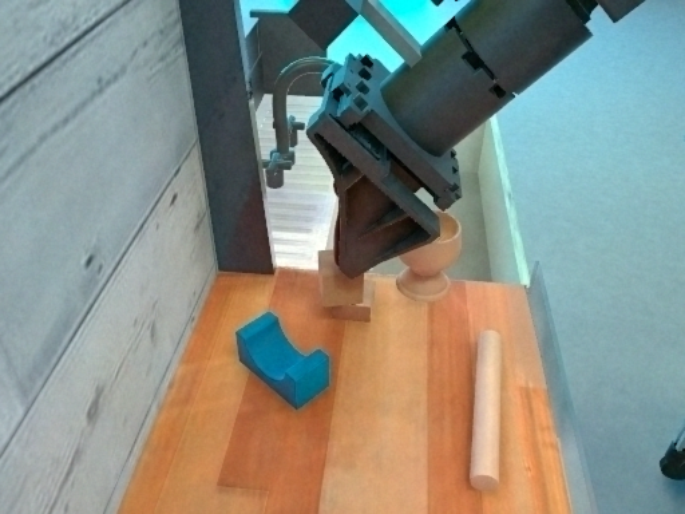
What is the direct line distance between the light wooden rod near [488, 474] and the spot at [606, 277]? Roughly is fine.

112 cm.

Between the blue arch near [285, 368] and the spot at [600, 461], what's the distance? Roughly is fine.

77 cm.

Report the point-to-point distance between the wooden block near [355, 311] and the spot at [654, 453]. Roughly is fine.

79 cm.

